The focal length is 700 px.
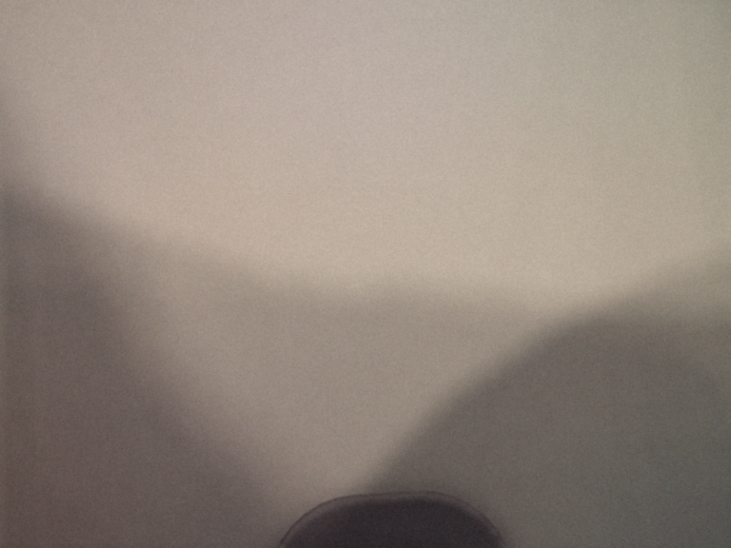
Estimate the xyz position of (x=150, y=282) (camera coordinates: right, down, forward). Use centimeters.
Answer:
(-1.4, 0.1, 4.7)

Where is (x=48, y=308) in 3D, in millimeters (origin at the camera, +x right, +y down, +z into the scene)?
(-21, 2, 47)

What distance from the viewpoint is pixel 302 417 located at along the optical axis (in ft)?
0.151

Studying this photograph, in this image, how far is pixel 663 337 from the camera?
47 millimetres

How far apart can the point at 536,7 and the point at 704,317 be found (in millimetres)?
24

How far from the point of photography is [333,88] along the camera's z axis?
0.049 metres

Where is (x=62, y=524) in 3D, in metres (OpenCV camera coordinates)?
(-0.019, 0.016, 0.045)

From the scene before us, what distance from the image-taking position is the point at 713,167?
49 mm

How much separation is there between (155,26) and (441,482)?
1.44 inches

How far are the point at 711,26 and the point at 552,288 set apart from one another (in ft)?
0.075

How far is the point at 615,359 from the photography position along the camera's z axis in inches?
1.84

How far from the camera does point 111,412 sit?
0.046 metres

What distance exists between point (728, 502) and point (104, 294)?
0.142ft

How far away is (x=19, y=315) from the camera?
0.047 metres

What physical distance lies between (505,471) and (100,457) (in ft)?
0.087

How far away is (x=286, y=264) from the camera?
47mm

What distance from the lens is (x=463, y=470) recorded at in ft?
0.150

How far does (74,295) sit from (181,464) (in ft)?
0.044
